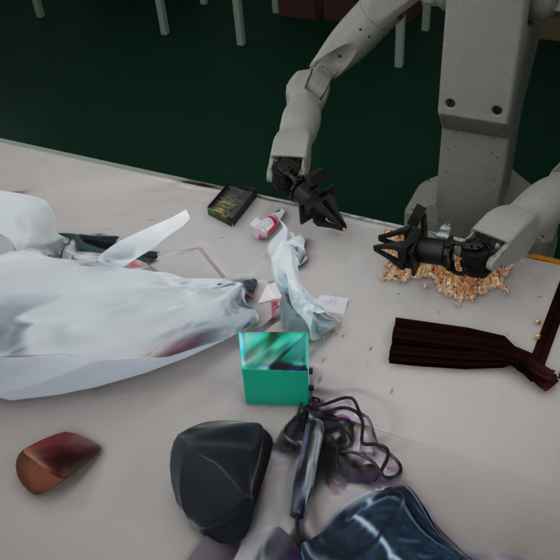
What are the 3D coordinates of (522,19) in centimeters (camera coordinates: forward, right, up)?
(173.9, 55.8, 59.9)

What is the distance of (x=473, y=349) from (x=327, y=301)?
0.339 m

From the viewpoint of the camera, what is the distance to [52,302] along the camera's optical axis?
1.519 m

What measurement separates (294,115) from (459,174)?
1.702ft

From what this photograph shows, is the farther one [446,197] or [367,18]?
[446,197]

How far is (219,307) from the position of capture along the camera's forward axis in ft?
5.184

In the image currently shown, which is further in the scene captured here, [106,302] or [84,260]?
[84,260]

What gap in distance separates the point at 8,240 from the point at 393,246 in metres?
0.856

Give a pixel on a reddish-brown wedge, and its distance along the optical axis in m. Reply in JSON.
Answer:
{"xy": [37, 467], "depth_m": 1.333}

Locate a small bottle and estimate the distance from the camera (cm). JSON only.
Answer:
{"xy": [269, 222], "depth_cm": 185.5}

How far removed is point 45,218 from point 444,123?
3.490 ft

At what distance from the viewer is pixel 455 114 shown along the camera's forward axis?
1962 millimetres

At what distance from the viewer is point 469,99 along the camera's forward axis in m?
1.917

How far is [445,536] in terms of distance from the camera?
1222mm

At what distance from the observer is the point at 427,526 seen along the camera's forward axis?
48.45 inches

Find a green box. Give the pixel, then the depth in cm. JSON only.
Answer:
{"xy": [263, 371], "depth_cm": 141.1}

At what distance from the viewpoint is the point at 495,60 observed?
182.4 centimetres

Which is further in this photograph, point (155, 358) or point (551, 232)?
point (551, 232)

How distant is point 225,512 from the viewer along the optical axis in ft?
3.923

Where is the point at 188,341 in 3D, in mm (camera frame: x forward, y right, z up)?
(1505, -182, -122)
